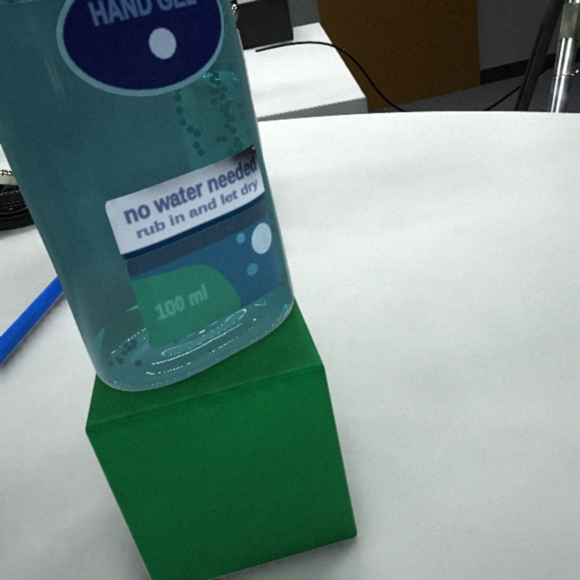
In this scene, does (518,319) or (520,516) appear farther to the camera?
(518,319)

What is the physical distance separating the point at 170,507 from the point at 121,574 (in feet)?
0.110

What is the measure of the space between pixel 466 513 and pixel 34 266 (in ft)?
0.943

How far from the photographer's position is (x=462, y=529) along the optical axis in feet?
0.463

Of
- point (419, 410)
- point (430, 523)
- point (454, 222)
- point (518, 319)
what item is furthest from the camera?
point (454, 222)

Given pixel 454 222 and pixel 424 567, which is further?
pixel 454 222

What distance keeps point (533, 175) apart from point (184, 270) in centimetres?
26.8

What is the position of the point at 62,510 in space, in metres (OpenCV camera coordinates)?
(-0.064, 0.062, 0.172)

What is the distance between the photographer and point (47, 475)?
0.612 ft

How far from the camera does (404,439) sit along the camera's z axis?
6.73 inches

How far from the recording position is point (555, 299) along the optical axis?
0.219m

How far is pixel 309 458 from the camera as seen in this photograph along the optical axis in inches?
5.15

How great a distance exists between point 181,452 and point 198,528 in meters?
0.021

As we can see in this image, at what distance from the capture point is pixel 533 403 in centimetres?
17.4

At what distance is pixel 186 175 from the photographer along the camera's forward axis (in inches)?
4.35

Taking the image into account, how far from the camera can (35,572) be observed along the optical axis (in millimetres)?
154

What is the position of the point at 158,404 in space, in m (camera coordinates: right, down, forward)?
(-0.026, 0.023, 0.121)
